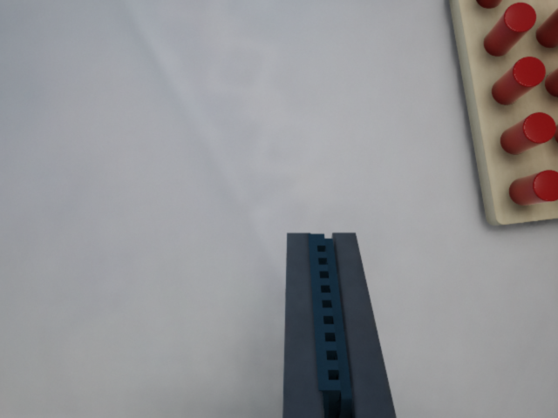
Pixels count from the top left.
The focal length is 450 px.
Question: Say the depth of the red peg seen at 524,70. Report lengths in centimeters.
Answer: About 20.8cm

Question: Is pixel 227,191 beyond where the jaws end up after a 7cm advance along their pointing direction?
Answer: Yep

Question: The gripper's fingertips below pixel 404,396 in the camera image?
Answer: Nope

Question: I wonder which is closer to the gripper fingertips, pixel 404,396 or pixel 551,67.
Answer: Pixel 404,396

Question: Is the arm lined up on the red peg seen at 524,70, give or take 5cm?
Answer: Nope

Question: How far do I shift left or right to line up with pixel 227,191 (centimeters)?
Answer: Left 4.1cm

